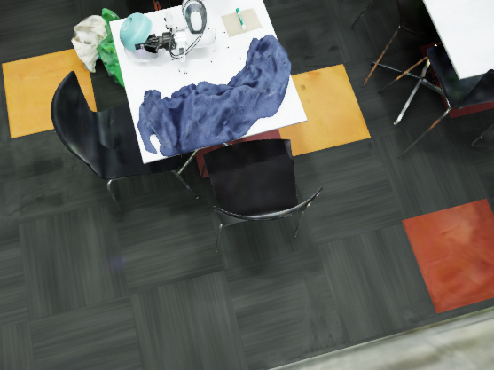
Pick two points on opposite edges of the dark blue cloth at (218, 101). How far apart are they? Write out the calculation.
Real span ≈ 74.1 cm
Edge pixels: (142, 139), (290, 66)
Apparent span = √((290 − 142)² + (139 − 66)²) = 165 px
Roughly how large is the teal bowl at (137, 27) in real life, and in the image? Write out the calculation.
Real span ≈ 15.6 cm
Edge pixels: (122, 43), (148, 17)
Apparent span = √((148 − 122)² + (43 − 17)²) = 37 px
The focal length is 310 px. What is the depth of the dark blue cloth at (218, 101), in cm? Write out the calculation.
Depth = focal length × real span / apparent span = 310 × 74.1 / 165 = 139.2 cm
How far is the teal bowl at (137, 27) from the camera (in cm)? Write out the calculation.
Depth = focal length × real span / apparent span = 310 × 15.6 / 37 = 130.7 cm
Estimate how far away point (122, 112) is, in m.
1.702
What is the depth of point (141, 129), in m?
1.379
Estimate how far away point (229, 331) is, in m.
1.905
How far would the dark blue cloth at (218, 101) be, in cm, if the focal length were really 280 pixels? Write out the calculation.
Depth = focal length × real span / apparent span = 280 × 74.1 / 165 = 125.7 cm
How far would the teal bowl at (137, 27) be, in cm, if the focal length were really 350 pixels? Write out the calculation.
Depth = focal length × real span / apparent span = 350 × 15.6 / 37 = 147.6 cm
